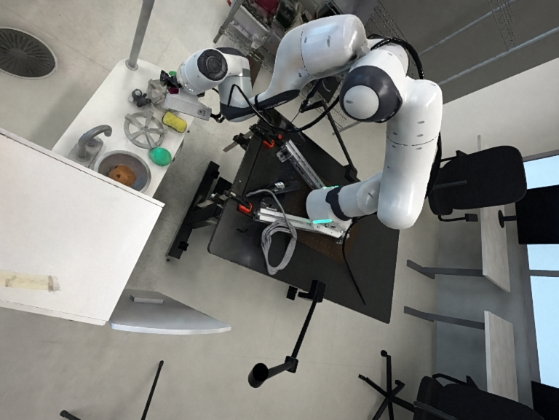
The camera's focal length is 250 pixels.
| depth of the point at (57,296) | 43.5 cm |
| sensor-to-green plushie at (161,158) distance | 89.1 cm |
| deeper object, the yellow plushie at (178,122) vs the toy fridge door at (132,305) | the yellow plushie |
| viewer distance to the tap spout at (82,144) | 69.2 cm |
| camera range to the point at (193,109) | 76.5 cm |
